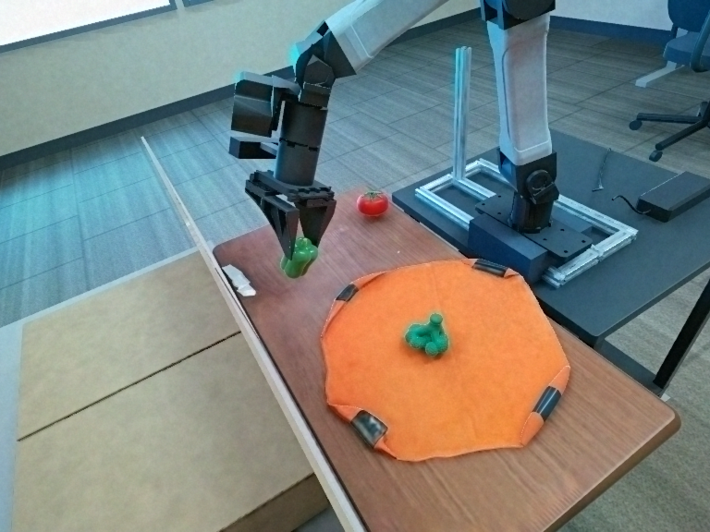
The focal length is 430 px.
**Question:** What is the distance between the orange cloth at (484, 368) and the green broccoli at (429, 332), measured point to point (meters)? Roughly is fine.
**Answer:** Approximately 0.08 metres.

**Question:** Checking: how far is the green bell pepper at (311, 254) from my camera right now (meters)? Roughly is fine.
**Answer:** Approximately 0.62 metres.

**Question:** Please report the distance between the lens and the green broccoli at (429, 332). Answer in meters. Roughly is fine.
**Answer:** Approximately 0.55 metres.

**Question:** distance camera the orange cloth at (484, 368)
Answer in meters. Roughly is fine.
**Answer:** Approximately 0.54 metres.

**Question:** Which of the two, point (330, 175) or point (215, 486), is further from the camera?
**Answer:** Point (330, 175).

